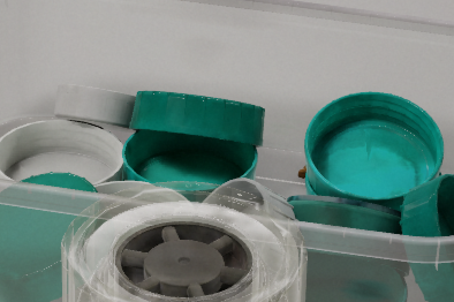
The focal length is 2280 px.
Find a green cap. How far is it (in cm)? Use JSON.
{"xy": [168, 106], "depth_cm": 67.4}
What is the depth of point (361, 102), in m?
0.681
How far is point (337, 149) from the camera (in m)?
0.680
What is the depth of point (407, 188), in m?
0.670
